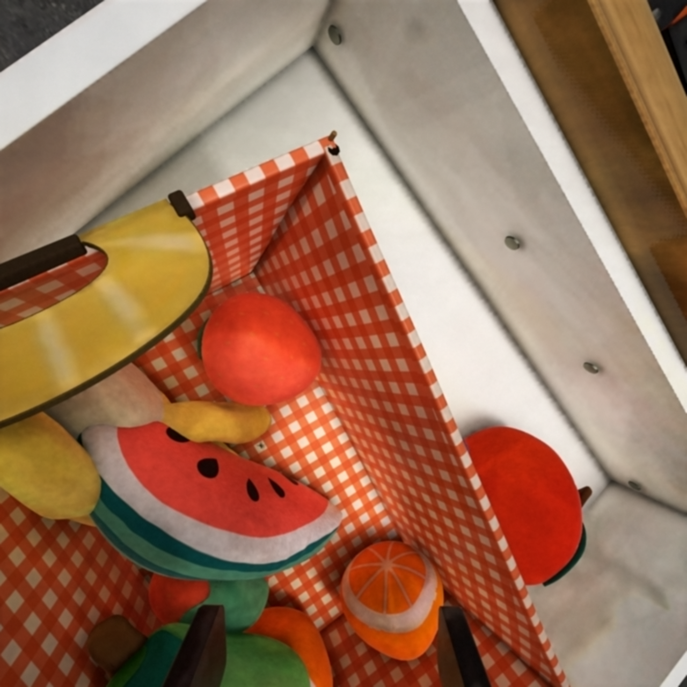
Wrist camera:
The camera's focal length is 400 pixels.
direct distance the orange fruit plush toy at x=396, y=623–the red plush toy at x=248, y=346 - 158 millimeters
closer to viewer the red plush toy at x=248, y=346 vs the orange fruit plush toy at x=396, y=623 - the red plush toy
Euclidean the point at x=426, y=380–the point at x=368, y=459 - 103 millimeters
